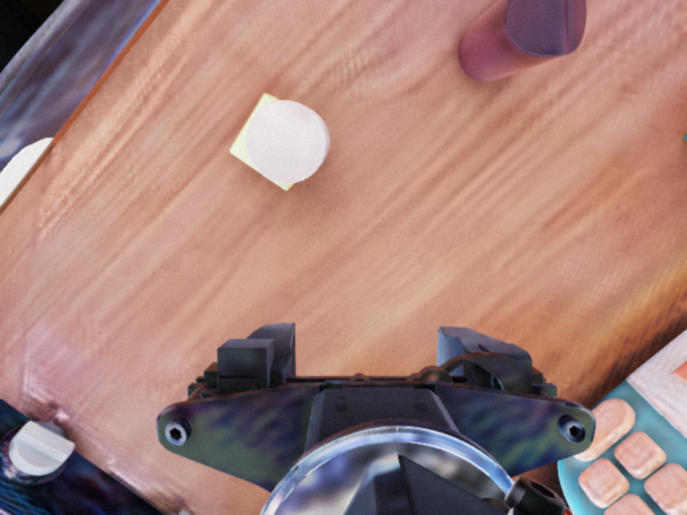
**Question:** Are my fingertips within 0.09 metres of the stove knob at pixel (29, 447)? True or false?
**Answer:** False

**Question:** Figure out whether the surface at (264, 497) lies left or right of the hand. Reply in plain English.
**Answer:** To bring the tool in line with the surface at (264, 497), nudge it left.

**Question:** In this wrist-cam shot, is the surface at (235, 57) on the left or the right side of the fingers? Reply in plain English.
**Answer:** Relative to my fingers, the surface at (235, 57) is on my left.

**Question:** how much to nudge the hand left or right for the surface at (598, 462)
I need it in meters. Reply in plain English.
**Answer:** Seen from the wrist camera, the surface at (598, 462) is offset from the fingertips by 0.114 metres right.

**Question:** What distance separates the surface at (235, 57) from the camera (meters)? Reply in plain English.
**Answer:** Along the camera's viewing axis, the surface at (235, 57) is 0.212 metres out.

**Question:** How far does the hand need to go straight ahead to be even with the surface at (264, 497) (meters)? Reply in plain English.
**Answer:** The fingertips would draw even with the surface at (264, 497) after a forward move of 0.101 metres.

**Question:** Based on the wrist camera image, which vertical direction must the end effector shift to point directly at the surface at (598, 462)? Reply in plain English.
**Answer:** To point right at the surface at (598, 462), the image-frame shift for the gripper is down.

**Question:** vertical distance from gripper axis to the surface at (264, 497) (end-effector frame) (meters)? Reply in plain English.
**Answer:** Viewed through the wrist-mounted camera, the surface at (264, 497) is displaced vertically from the gripper's boresight by 0.115 metres down.

